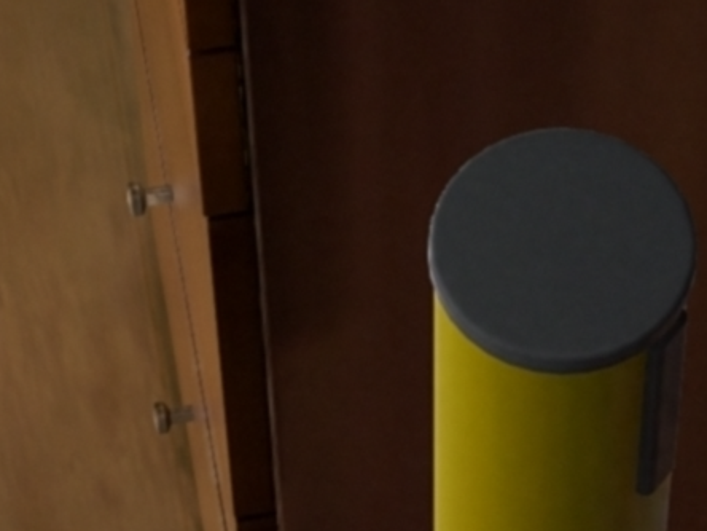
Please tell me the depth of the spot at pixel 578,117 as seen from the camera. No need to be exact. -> 1.7 m
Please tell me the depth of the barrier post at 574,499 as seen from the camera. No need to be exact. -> 1.4 m
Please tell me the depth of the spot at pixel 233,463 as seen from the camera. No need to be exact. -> 1.9 m
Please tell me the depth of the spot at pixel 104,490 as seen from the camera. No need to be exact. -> 2.4 m
